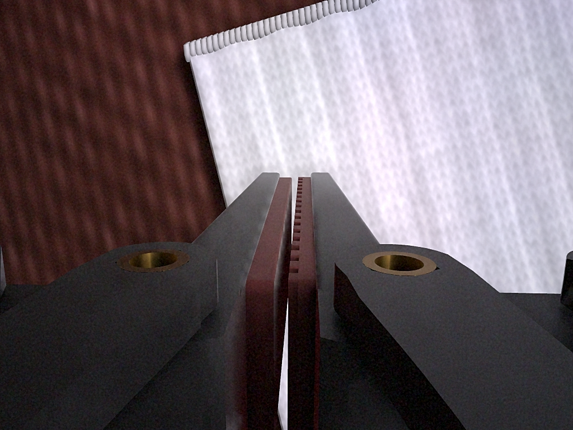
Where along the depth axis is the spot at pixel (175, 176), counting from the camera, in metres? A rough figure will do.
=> 0.16
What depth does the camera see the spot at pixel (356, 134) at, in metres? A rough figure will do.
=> 0.14
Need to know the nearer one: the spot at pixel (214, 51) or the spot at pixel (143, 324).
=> spot at pixel (143, 324)
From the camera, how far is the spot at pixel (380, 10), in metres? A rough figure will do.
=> 0.14
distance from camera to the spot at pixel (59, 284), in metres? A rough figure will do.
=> 0.04
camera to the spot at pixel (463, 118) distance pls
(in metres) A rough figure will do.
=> 0.14
